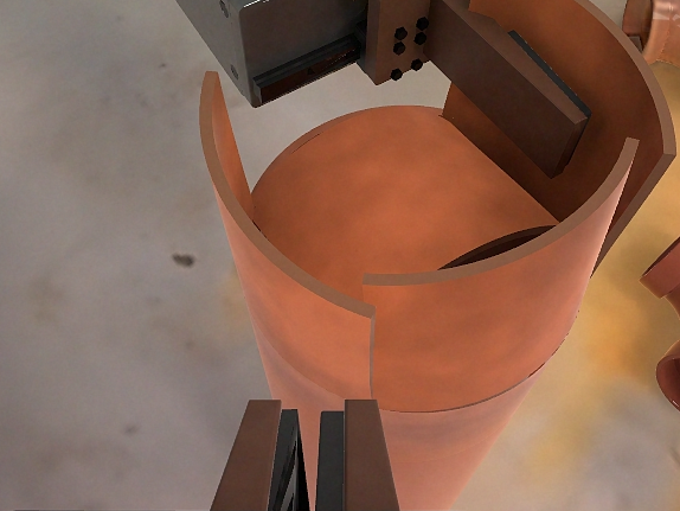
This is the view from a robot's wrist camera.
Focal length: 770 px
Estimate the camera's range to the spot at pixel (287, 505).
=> The camera is 8.2 cm from the spot at pixel (287, 505).
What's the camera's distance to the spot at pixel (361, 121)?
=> 24.8 cm.
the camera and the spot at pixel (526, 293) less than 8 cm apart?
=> No
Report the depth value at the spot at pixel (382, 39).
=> Somewhere near 23.3 cm.
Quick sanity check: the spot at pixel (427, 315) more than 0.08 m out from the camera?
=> Yes
